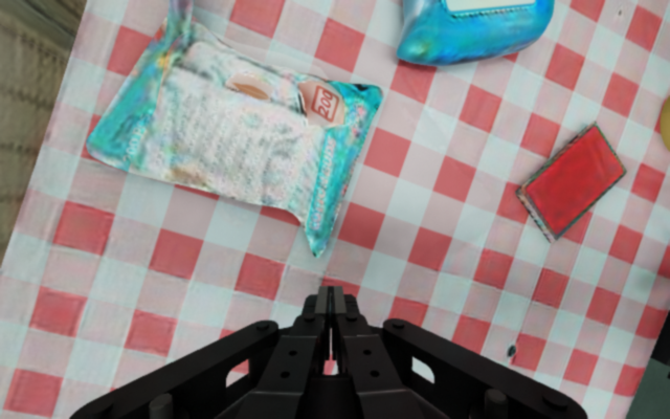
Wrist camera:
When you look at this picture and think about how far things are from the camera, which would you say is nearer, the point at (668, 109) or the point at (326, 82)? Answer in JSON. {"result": "point at (326, 82)"}
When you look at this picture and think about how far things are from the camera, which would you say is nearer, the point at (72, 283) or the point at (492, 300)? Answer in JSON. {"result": "point at (72, 283)"}
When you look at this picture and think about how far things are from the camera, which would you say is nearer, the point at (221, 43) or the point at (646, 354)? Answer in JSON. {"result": "point at (221, 43)"}
